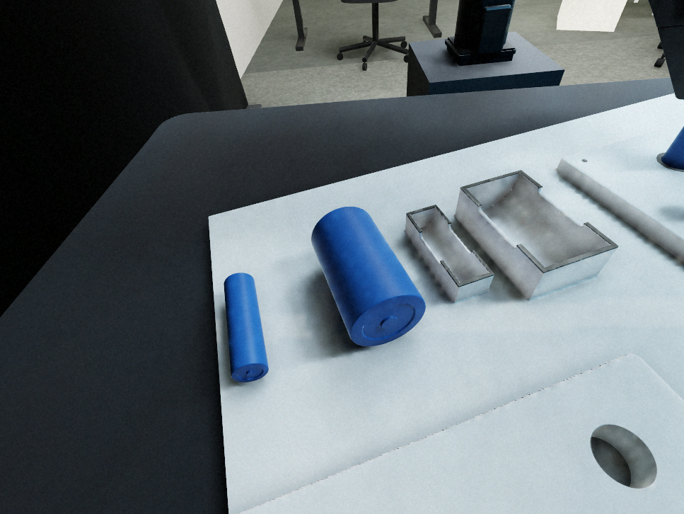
Need depth of the spot at (x=528, y=499) from the camera. (Unit: cm) No need to be exact. Tell me briefly.

The depth at the spot at (x=528, y=499) is 9 cm.

Kindly provide the distance between the large blue cylinder at pixel (x=337, y=239) and the thin blue rod at pixel (x=244, y=334). (Unit: cm) No need to be exact. Use a full sentence.

The distance from the large blue cylinder at pixel (x=337, y=239) to the thin blue rod at pixel (x=244, y=334) is 6 cm.

Estimate the distance that separates the spot at (x=402, y=434) and the spot at (x=528, y=45). (Unit: cm) No need to be exact. Use a full sentence.

The 3D distance between the spot at (x=402, y=434) and the spot at (x=528, y=45) comes to 47 cm.

The spot at (x=416, y=279) and the spot at (x=32, y=447): distance? (Unit: cm) No need to be exact. Use a full sentence.

Measured point to point, the spot at (x=416, y=279) and the spot at (x=32, y=447) are 18 cm apart.

farther from camera: the thin blue rod at pixel (x=244, y=334) than the spot at (x=522, y=111)?

No

As seen in the photo, which lies farther from the camera: the large blue cylinder at pixel (x=337, y=239) or the spot at (x=528, y=45)? Use a full sentence.

Comparing the spot at (x=528, y=45) and the large blue cylinder at pixel (x=337, y=239), the more distant object is the spot at (x=528, y=45).

Quick one: depth of the spot at (x=402, y=434)? (Unit: cm) No need to be exact. Tell me briefly.

The depth of the spot at (x=402, y=434) is 12 cm.

